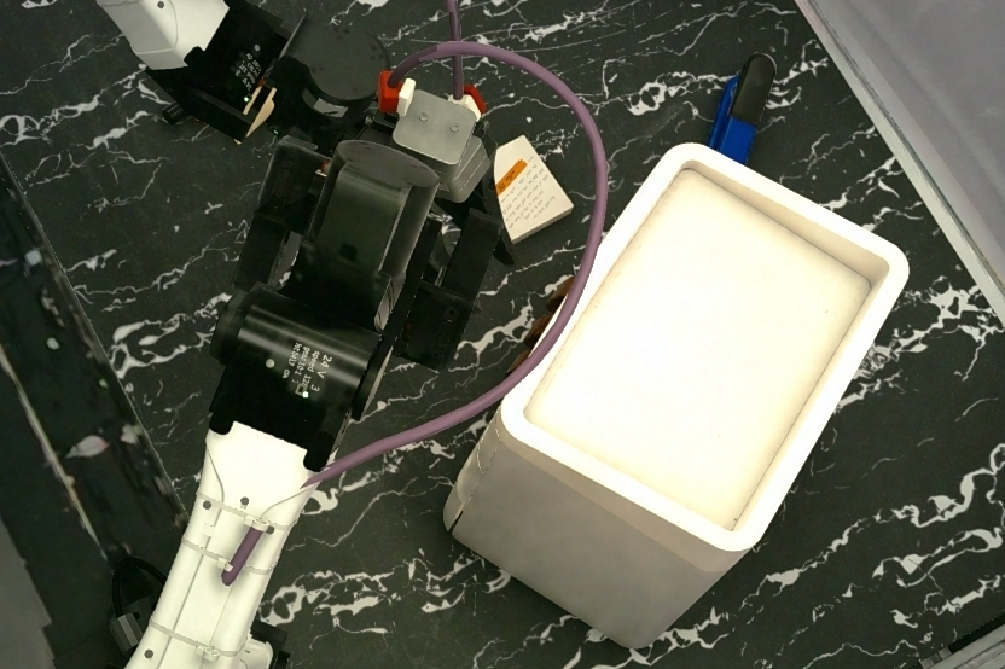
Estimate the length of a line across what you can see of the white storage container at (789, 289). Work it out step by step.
Physical size ≈ 36.8 cm
Edges: (549, 599), (802, 196)
Apparent size = √((802 - 549)² + (599 - 196)²) = 476 px
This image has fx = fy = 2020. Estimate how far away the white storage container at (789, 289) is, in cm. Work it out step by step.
Depth = focal length × physical size / apparent size = 2020 × 36.8 / 476 = 156.2 cm
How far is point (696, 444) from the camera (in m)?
1.397
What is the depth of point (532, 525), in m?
1.475
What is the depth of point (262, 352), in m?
1.018
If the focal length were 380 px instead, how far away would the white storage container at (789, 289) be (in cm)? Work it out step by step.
Depth = focal length × physical size / apparent size = 380 × 36.8 / 476 = 29.4 cm
